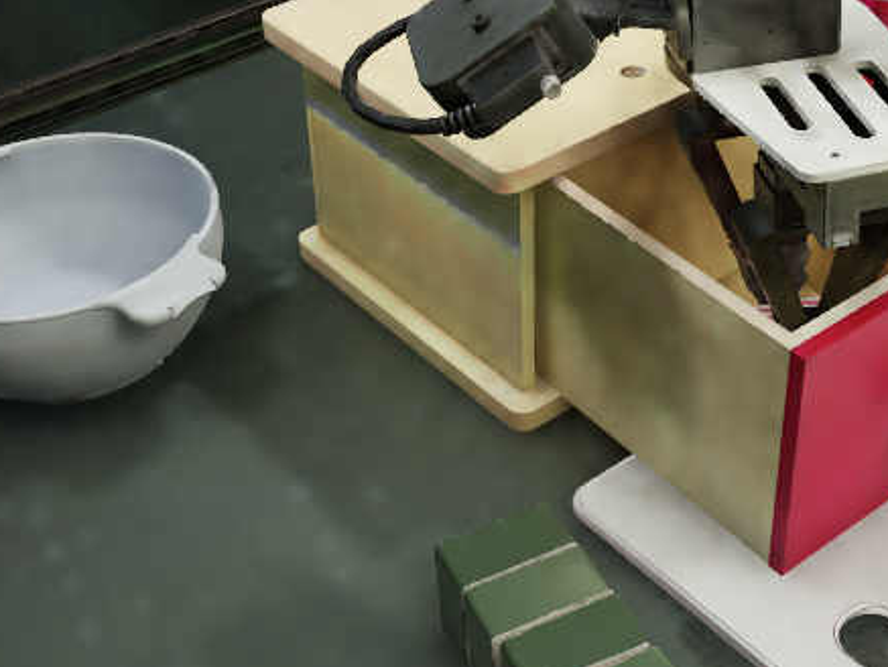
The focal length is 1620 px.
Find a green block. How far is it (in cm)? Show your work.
Pixel: (547, 594)
Opposite edges: (469, 657), (583, 550)
Span in pixels = √((583 − 469)² + (657 − 550)²) = 156 px
Actual span ≈ 4.5 cm
Depth = focal length × actual span ÷ span in pixels = 1620 × 4.5 ÷ 156 = 46.7 cm
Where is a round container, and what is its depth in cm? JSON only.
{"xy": [3, 269], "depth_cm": 63.5}
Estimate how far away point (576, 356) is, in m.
0.55
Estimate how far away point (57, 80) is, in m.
0.75
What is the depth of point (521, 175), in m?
0.51
